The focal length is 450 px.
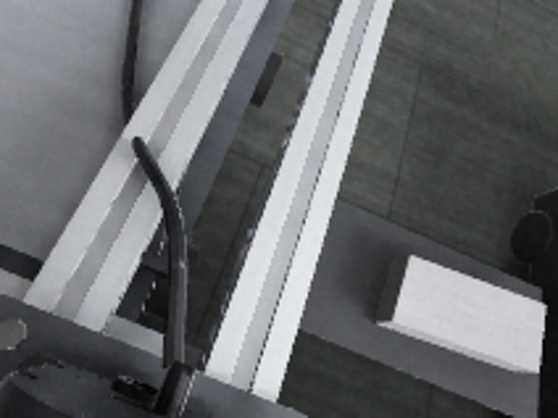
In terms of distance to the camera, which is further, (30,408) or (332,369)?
(332,369)

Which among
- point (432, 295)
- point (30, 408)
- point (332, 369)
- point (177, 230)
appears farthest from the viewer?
point (332, 369)

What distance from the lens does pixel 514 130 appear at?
4.217 ft

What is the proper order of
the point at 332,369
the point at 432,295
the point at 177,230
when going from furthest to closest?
the point at 332,369 > the point at 432,295 > the point at 177,230

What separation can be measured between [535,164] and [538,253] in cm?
33.2

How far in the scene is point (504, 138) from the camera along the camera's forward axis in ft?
4.153

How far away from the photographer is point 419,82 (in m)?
1.234

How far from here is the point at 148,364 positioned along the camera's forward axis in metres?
0.174

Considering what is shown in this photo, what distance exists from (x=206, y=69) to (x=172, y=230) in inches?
3.70

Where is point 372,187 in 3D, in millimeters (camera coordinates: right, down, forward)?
(227, -69, 1104)

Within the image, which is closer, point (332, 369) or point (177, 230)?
point (177, 230)

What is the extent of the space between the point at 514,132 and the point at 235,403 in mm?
1341

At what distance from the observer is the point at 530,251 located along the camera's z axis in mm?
1097

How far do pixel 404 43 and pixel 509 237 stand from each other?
0.604m

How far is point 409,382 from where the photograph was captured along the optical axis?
1.014 metres

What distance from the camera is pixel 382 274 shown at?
38.9 centimetres

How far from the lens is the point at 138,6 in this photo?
234 mm

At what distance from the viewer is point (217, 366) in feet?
0.608

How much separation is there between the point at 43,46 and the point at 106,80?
0.122ft

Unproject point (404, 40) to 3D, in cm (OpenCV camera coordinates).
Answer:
(37.1, -51.5, 126.0)

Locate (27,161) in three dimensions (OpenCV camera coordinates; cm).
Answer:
(-11.8, -2.5, 20.6)

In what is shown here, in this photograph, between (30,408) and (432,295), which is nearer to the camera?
(30,408)

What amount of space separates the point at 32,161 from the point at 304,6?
3.771 feet
